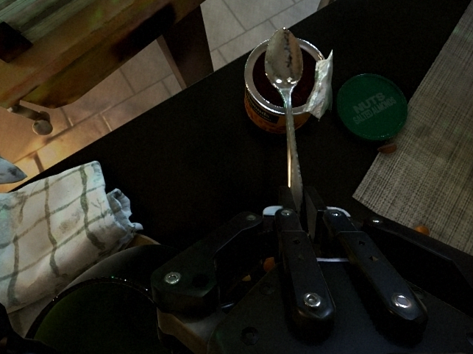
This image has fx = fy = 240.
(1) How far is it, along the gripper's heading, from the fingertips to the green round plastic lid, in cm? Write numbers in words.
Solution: fourteen centimetres
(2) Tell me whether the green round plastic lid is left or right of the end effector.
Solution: right
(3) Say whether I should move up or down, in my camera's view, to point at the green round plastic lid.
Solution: up
